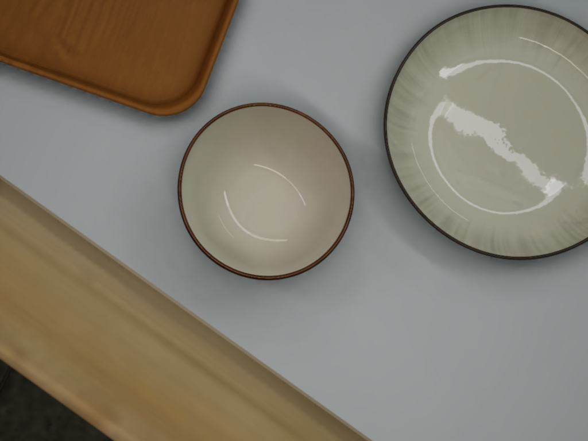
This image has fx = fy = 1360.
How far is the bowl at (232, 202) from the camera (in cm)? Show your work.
True span ≈ 11.6 cm
Edge pixels: (185, 151), (345, 231)
Span in the image = sqrt((345 - 185)^2 + (231 - 151)^2) = 179 px
Distance from the camera = focal length * true span / span in the image = 1360 * 11.6 / 179 = 88.1 cm
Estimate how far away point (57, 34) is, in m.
0.956
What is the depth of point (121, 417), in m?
0.928
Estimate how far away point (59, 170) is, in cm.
94.0
